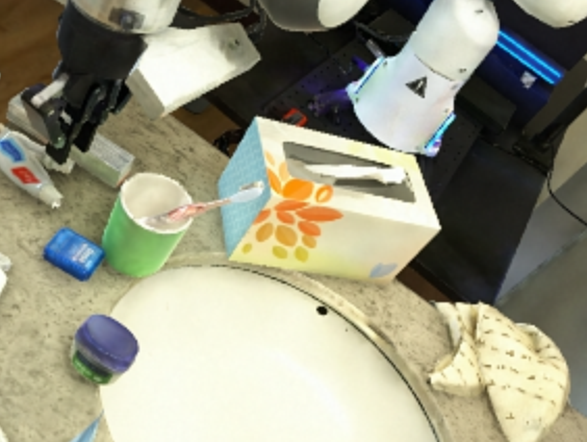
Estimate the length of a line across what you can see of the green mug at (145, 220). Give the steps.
Actual size: about 10.6 cm
Edges: (114, 267), (172, 180)
Apparent size = sqrt((172 - 114)^2 + (267 - 180)^2) = 105 px
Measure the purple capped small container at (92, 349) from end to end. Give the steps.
Actual size: about 5.9 cm
Edges: (79, 372), (124, 327)
Apparent size = sqrt((124 - 79)^2 + (372 - 327)^2) = 64 px
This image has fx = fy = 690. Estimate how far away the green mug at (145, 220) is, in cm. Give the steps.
Depth = focal length * actual size / apparent size = 690 * 10.6 / 105 = 69.7 cm
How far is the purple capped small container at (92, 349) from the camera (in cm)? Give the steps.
Depth = focal length * actual size / apparent size = 690 * 5.9 / 64 = 63.6 cm
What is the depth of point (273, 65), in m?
1.19
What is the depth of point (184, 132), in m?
0.90
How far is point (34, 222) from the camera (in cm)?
70.8
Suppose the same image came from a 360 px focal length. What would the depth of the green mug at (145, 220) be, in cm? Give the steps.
Depth = focal length * actual size / apparent size = 360 * 10.6 / 105 = 36.3 cm
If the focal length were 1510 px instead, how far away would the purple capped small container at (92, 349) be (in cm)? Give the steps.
Depth = focal length * actual size / apparent size = 1510 * 5.9 / 64 = 139.2 cm
